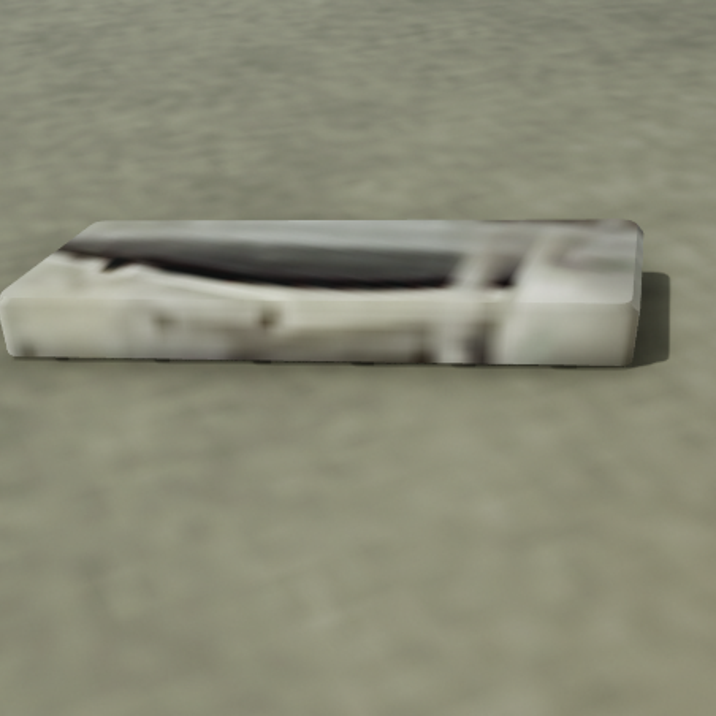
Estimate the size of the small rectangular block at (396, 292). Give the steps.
Actual span ≈ 9.2 cm
Edge pixels: (1, 292), (641, 292)
Apparent span = 641 - 1 = 640 px
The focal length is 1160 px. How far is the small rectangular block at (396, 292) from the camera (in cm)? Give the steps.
Depth = focal length × actual span / apparent span = 1160 × 9.2 / 640 = 16.7 cm
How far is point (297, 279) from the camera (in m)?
0.169
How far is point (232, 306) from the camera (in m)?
0.166
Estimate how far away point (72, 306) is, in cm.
16.9
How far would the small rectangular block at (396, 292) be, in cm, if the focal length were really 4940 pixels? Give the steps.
Depth = focal length × actual span / apparent span = 4940 × 9.2 / 640 = 71.0 cm
